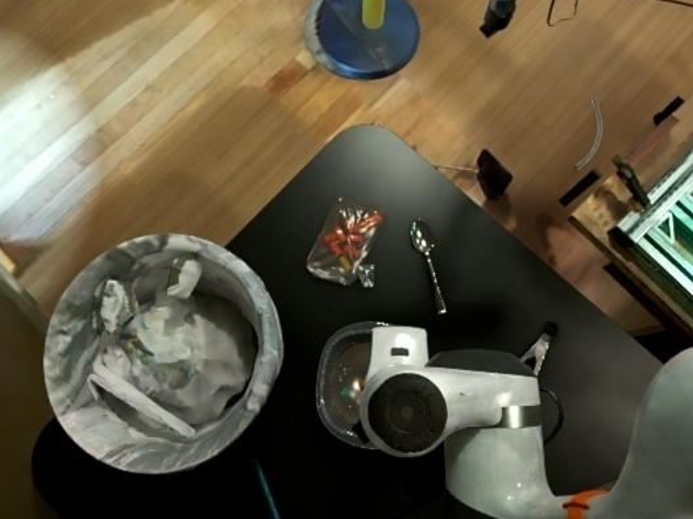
quick q: the crumpled paper at 182,339 under 50 centimetres from the cam? (yes/no)
No

From this vantage point, how far off is point 468,227 in cm?
109.6 centimetres

Please report the distance between the lens and point 361,403. Measure in cm.
63.9 centimetres

how far behind point 492,332, depth-wise, is point 663,8 in cm?
87.4 centimetres

Can you tell if point 598,46 is more than 300 centimetres away from the camera? (yes/no)
No

What depth does the camera see point 650,214 at in cm?
101.7 centimetres

I want to know how far the crumpled paper at 182,339 is from point 663,8. Measure in cm.
179.5 centimetres

